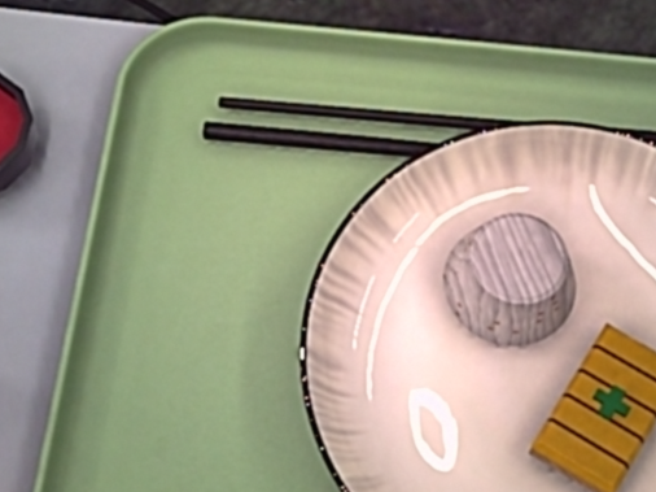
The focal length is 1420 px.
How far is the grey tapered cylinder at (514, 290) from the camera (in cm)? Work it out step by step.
True span ~ 4.8 cm
Edge pixels: (481, 224), (539, 341)
Apparent span = sqrt((539 - 481)**2 + (341 - 224)**2) = 131 px
Depth = focal length * true span / apparent span = 1420 * 4.8 / 131 = 52.0 cm
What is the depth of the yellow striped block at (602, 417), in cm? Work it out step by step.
True span ~ 5.4 cm
Edge pixels: (568, 477), (645, 344)
Apparent span = sqrt((645 - 568)**2 + (477 - 344)**2) = 154 px
Depth = focal length * true span / apparent span = 1420 * 5.4 / 154 = 49.8 cm
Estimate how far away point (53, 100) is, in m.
0.563
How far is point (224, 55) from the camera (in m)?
0.571
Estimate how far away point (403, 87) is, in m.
0.568
